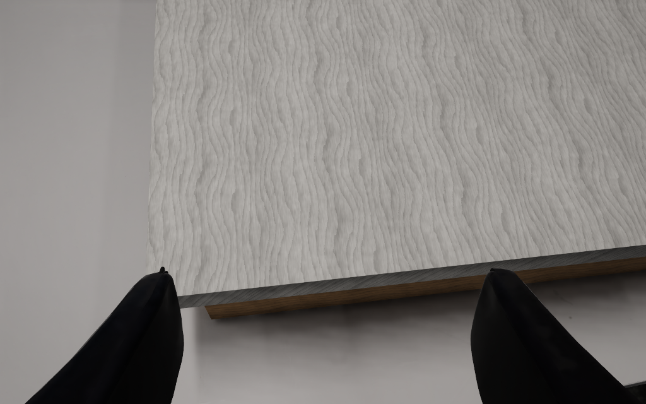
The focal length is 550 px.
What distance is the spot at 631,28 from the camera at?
~0.41 metres.

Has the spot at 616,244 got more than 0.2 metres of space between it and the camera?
Yes.

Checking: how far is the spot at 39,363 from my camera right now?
~0.38 metres.

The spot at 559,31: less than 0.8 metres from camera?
Yes.

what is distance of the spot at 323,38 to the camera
~0.40 metres.

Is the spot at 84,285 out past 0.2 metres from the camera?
Yes.

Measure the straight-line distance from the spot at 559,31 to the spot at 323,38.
~0.18 metres.

